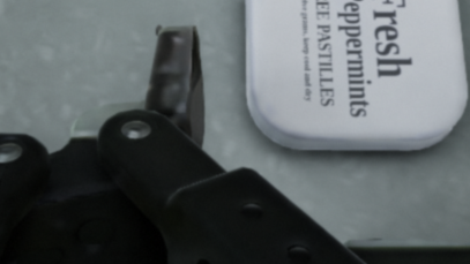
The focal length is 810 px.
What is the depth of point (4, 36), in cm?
20.1
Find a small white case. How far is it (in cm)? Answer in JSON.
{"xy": [345, 78], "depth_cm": 18.1}
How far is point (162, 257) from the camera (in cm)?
12.6
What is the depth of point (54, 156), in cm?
12.5
